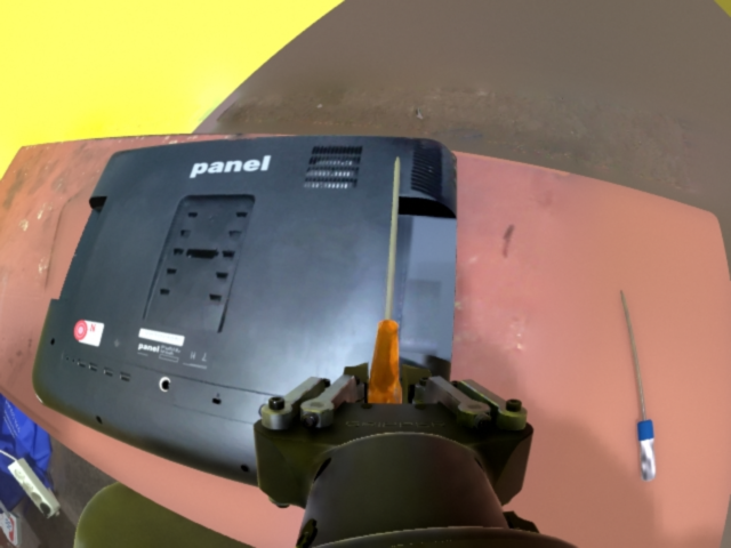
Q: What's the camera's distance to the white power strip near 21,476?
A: About 62.4 centimeters.
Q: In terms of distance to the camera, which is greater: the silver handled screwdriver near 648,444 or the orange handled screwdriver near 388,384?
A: The silver handled screwdriver.
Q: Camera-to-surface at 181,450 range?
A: About 26.5 centimeters.
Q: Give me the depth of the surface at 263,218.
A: About 33.1 centimeters.
